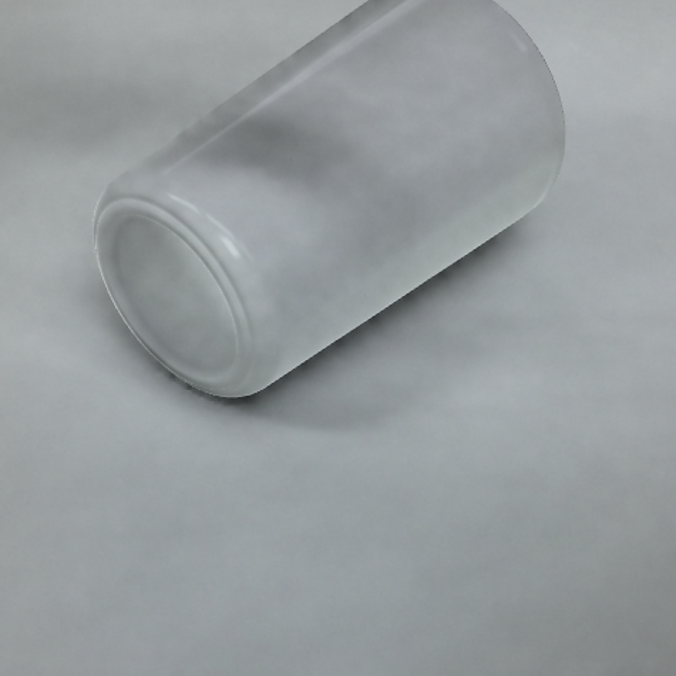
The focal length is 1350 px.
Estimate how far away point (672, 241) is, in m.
0.45
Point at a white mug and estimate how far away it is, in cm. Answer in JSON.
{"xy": [343, 187], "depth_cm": 35.8}
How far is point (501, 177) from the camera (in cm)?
39.6
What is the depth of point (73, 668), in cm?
30.5
